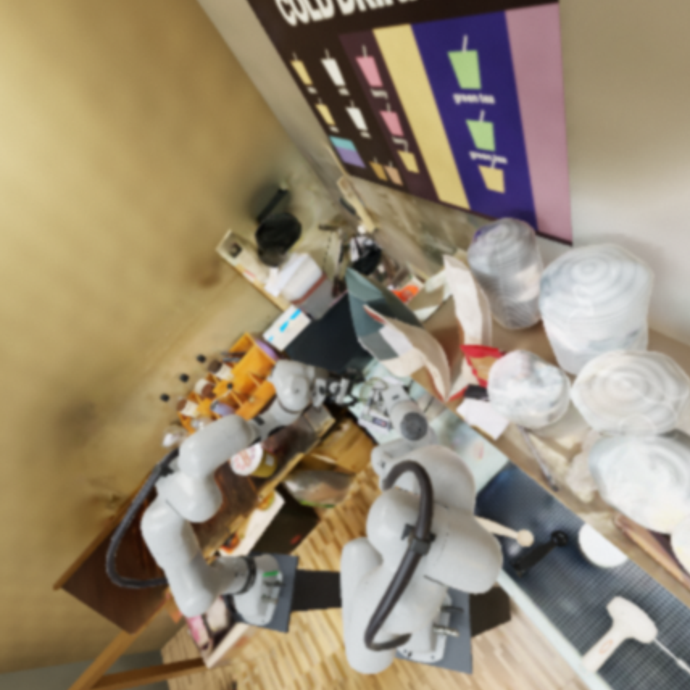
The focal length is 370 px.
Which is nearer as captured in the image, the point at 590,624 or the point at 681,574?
the point at 681,574

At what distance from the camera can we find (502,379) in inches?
21.51

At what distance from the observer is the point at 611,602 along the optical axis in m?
0.732

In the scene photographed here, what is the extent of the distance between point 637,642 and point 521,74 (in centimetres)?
110.4

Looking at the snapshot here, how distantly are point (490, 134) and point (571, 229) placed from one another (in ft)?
0.681

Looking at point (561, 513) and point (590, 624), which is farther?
point (561, 513)

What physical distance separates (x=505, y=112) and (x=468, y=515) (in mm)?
619

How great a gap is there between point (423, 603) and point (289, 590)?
886mm

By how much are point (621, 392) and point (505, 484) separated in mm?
698

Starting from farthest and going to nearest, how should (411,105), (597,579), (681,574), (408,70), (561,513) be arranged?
(561,513) > (597,579) > (411,105) > (408,70) > (681,574)

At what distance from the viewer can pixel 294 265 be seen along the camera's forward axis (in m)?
1.525

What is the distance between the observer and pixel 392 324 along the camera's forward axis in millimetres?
664

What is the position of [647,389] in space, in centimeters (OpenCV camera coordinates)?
(36.4, 6.0, 42.3)

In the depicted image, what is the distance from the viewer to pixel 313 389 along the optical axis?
1205 mm

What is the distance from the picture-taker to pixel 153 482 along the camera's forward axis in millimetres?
906

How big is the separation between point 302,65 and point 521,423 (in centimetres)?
92.4

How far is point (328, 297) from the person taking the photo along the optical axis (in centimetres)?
165.4

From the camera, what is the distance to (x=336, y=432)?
186.6cm

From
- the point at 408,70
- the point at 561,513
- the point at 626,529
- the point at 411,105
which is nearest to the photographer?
the point at 626,529

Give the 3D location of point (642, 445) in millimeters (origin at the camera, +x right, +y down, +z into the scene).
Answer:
(363, 129, 420)

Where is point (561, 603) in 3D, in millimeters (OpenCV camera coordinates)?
(535, 647, 804)

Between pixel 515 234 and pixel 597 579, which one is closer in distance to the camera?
pixel 515 234

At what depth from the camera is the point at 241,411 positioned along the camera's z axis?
151.8cm
